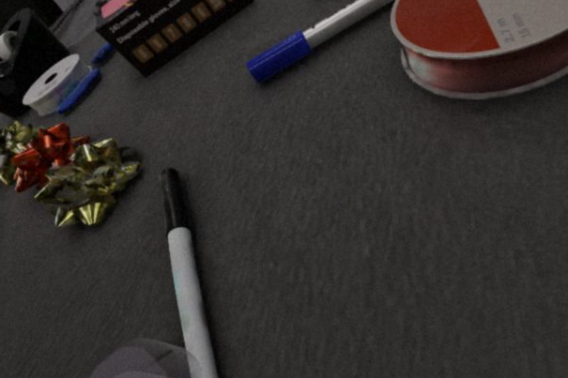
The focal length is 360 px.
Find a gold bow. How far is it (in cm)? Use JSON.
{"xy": [103, 177], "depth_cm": 23.4}
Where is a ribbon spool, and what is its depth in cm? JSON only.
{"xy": [536, 29], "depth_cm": 14.1}
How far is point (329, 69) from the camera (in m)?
0.23
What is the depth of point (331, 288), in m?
0.14
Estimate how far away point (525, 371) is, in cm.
10.5
